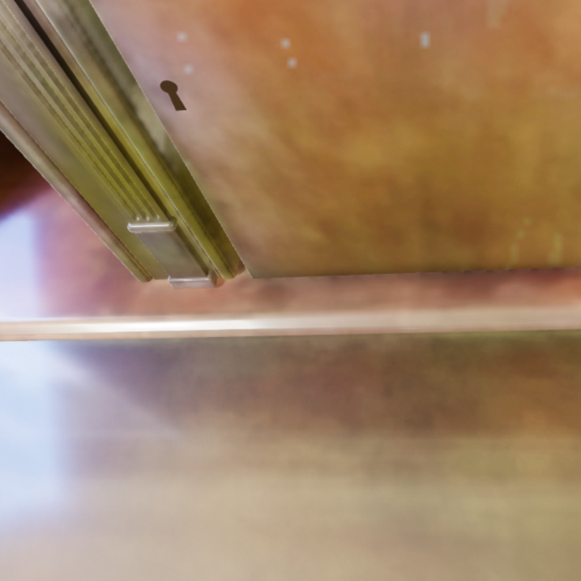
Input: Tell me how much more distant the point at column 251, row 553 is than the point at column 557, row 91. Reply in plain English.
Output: The range offset of the point at column 251, row 553 beyond the point at column 557, row 91 is 6.8 centimeters.
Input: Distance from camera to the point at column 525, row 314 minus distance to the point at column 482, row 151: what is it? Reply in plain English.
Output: The point at column 525, row 314 is more remote from the camera than the point at column 482, row 151 by 5.2 centimeters.
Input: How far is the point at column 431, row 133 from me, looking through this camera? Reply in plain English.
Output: The z-distance from the camera to the point at column 431, row 133 is 16.6 centimeters.
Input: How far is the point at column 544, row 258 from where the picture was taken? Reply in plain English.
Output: The distance from the camera to the point at column 544, row 258 is 22.0 centimeters.
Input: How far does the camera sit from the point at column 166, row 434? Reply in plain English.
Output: From where the picture was taken, the point at column 166, row 434 is about 24.1 centimeters away.
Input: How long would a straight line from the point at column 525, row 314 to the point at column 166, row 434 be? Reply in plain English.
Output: The point at column 525, row 314 and the point at column 166, row 434 sit about 14.3 centimeters from each other.
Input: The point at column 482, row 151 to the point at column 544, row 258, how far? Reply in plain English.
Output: The distance of the point at column 482, row 151 from the point at column 544, row 258 is about 7.0 centimeters.
